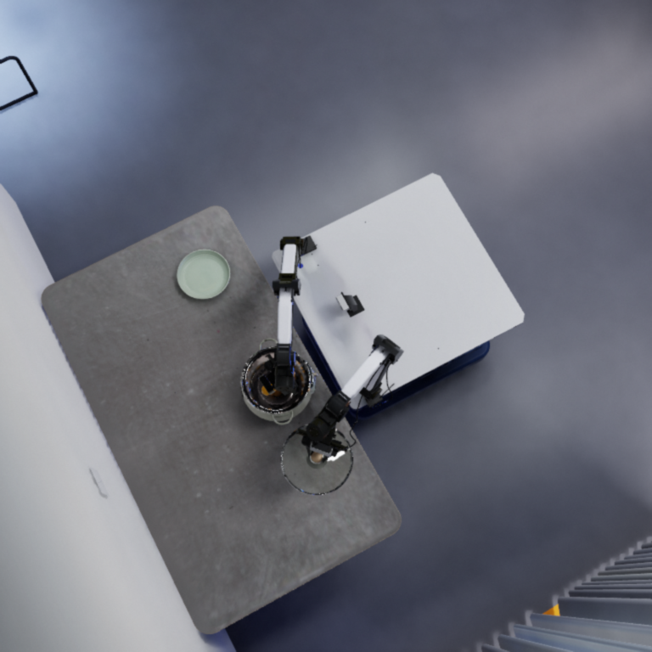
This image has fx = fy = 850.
What depth would a depth sensor at the camera report for the point at (574, 647)?

2.66 m

Tell me which of the point at (592, 432) and the green plate at pixel (205, 278) sits nearer to the lens.

the green plate at pixel (205, 278)

If I'm looking through this camera, how far away is the point at (74, 427)?

2.55 m

Depth reading at the point at (152, 336)?

3.10 m

Depth of the point at (43, 147) from the viewer?

4.16 m

What's the camera depth reading for the point at (412, 307)?

3.11 m

Distance of the point at (336, 301) from the lens?

3.13 m

I'd like to know the distance between the green plate at pixel (205, 278) and the point at (574, 647).

1.77 m

